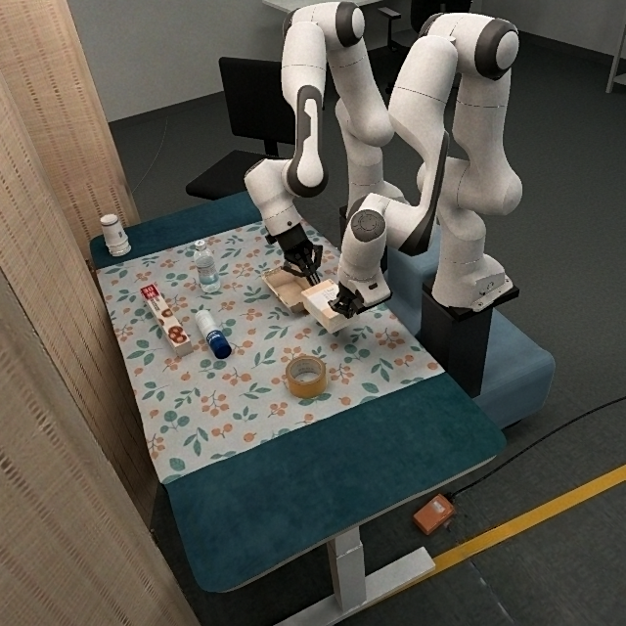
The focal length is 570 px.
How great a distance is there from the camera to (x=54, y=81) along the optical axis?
173.3cm

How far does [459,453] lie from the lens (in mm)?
1229

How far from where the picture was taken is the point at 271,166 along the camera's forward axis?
56.12 inches

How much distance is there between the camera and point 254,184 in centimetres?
141.3

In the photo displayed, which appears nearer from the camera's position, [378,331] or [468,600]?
[378,331]

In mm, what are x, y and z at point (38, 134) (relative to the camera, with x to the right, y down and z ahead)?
(-857, -558, 1793)

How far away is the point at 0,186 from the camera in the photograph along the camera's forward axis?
1.27 m

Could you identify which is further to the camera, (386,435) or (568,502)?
(568,502)

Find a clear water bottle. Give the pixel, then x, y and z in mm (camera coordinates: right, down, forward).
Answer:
(205, 259), at (-308, -153, 1652)

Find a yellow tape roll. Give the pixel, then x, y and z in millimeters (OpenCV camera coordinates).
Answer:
(299, 363), at (-33, 125, 1421)

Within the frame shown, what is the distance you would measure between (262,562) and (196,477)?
25.1 centimetres

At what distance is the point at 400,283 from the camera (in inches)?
73.24

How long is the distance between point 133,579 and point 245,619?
34.26 inches

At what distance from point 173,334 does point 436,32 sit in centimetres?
95.9

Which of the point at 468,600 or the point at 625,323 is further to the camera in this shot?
the point at 625,323

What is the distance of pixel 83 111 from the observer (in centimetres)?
181.8

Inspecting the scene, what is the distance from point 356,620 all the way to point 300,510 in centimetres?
75.2

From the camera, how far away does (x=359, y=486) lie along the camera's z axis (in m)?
1.19

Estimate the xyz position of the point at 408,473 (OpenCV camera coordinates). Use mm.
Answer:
(200, 337, 1202)
